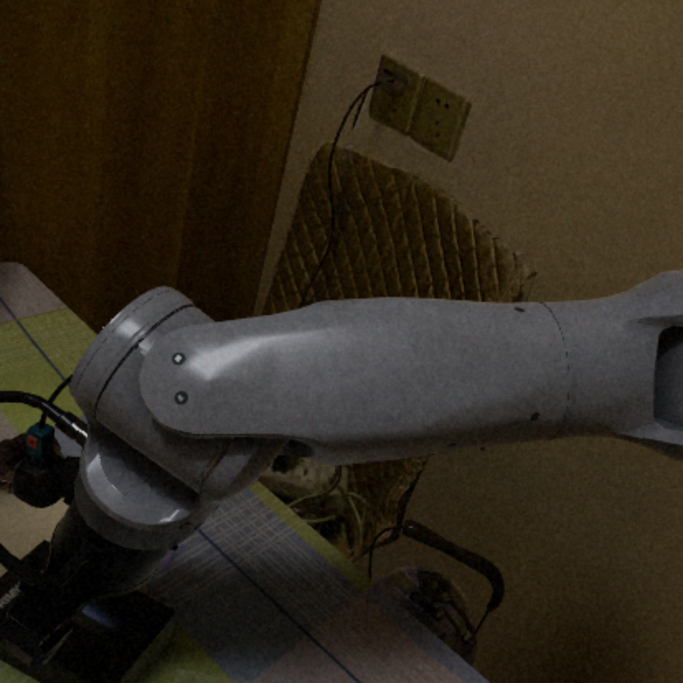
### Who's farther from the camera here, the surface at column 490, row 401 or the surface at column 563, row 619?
The surface at column 563, row 619 sits farther back.

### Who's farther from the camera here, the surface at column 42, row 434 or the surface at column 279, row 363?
The surface at column 42, row 434 sits farther back.

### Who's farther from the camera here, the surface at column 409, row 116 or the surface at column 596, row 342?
The surface at column 409, row 116 sits farther back.

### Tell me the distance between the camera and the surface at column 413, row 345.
It's 13.3 inches away.

